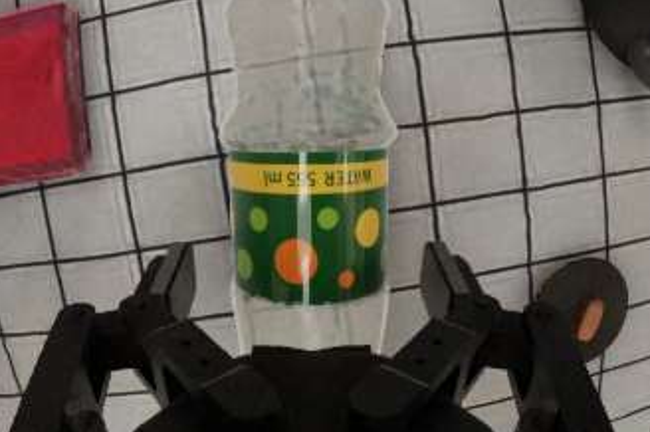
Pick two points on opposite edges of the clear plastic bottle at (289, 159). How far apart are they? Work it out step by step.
True size ≈ 5.8 cm
Edge pixels: (228, 159), (387, 159)
Size in pixels = 387 − 228 = 159 px
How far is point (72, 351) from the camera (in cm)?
12.3
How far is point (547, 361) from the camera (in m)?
0.119
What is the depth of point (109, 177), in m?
0.236
